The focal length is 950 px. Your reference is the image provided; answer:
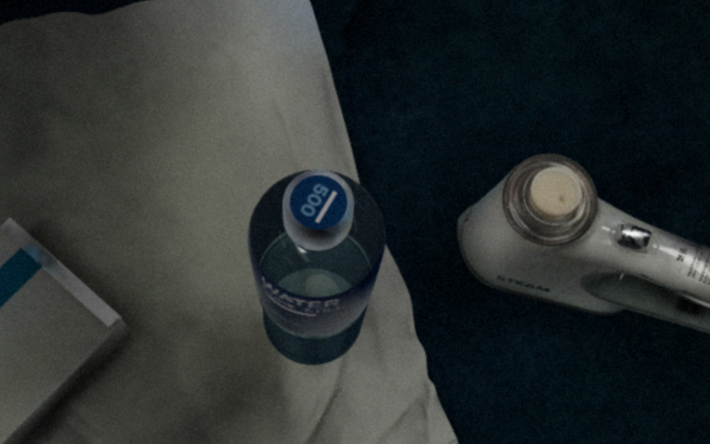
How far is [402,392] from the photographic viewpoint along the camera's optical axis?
61.8cm

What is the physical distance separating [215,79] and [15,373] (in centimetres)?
24.5

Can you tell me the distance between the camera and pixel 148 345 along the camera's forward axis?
0.61 m

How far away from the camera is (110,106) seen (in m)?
0.66

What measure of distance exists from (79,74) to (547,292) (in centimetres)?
35.6

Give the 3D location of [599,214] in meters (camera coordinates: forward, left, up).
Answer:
(0.570, -0.148, 0.004)

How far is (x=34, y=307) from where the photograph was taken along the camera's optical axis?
579 millimetres

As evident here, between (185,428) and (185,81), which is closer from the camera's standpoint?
(185,428)

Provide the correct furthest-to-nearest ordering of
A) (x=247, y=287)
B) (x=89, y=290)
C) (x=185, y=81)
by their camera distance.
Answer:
(x=185, y=81) → (x=247, y=287) → (x=89, y=290)

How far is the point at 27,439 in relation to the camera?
0.59 metres

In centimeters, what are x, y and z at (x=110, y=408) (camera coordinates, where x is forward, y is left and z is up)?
(59.9, 15.4, -11.8)

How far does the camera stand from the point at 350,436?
0.61 m

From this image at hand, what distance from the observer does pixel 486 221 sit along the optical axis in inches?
23.36

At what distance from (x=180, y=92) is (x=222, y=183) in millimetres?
76

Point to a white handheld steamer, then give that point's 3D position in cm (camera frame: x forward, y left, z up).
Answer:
[589, 258], at (57.3, -14.3, -2.2)

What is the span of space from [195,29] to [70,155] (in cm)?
12.8

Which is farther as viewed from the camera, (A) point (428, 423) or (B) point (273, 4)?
(B) point (273, 4)

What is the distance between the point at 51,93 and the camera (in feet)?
2.18
